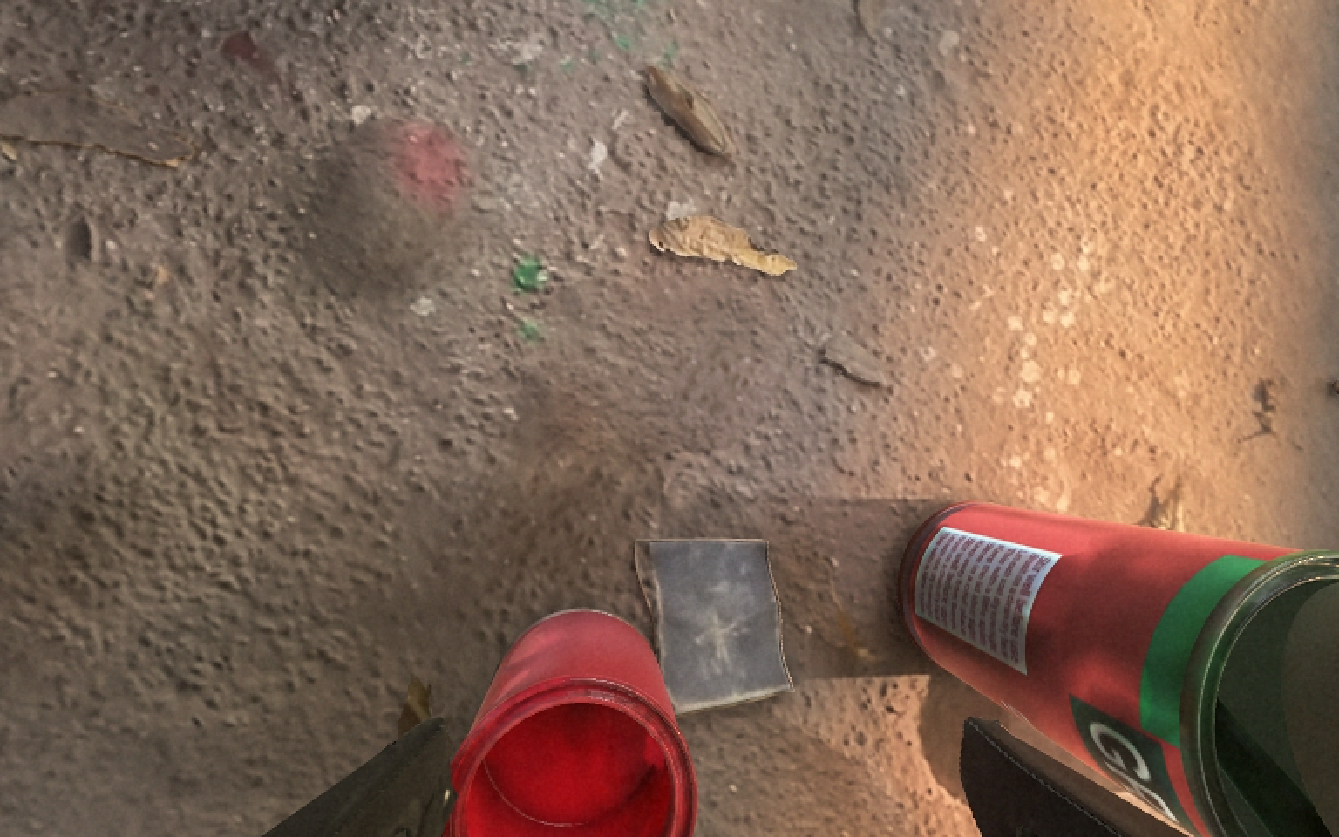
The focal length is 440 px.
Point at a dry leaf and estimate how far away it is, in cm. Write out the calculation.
Pixel: (701, 231)
Endpoints: (655, 227), (780, 253)
Size in the image = √((780 - 655)² + (253 - 227)²) = 128 px
Actual size ≈ 6.6 cm
Depth = focal length · actual size / size in the image = 440 · 6.6 / 128 = 22.7 cm
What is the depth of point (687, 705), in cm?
20.2
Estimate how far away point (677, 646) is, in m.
0.20
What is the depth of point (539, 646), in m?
0.17
